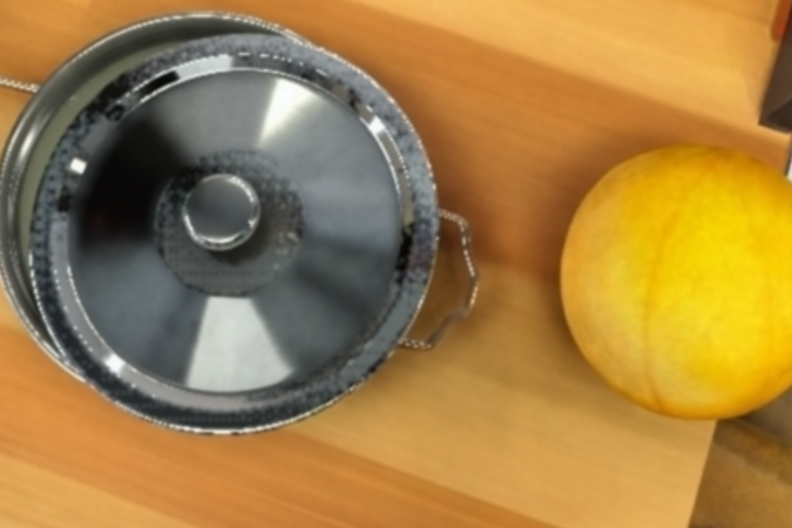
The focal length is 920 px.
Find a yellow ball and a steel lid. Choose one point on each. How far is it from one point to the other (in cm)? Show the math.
Yellow ball: at (660, 293), depth ≈ 19.6 cm
Steel lid: at (301, 224), depth ≈ 21.7 cm
Gap in the image plane ≈ 7.9 cm
Depth gap = 21.7 - 19.6 = 2.1 cm
Straight-line distance = √(gap in the image plane² + depth gap²) = √(7.9² + 2.1²) = 8.2 cm
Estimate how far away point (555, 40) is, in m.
0.263
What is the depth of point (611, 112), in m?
0.259
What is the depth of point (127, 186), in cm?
22.5
